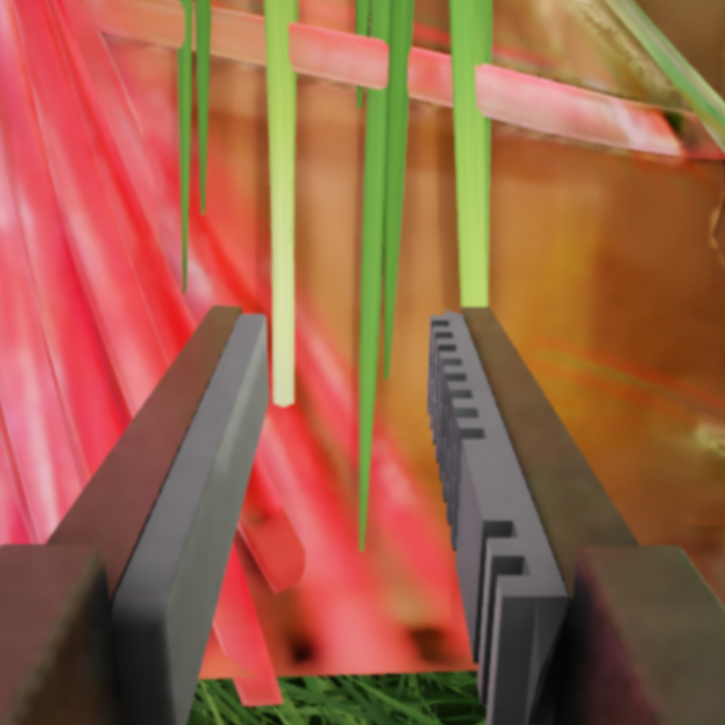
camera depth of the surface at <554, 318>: 22 cm
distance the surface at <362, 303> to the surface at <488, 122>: 6 cm
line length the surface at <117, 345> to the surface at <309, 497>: 6 cm
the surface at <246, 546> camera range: 22 cm
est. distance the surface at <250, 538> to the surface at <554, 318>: 10 cm
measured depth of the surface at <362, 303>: 22 cm
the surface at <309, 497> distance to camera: 22 cm
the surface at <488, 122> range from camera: 21 cm
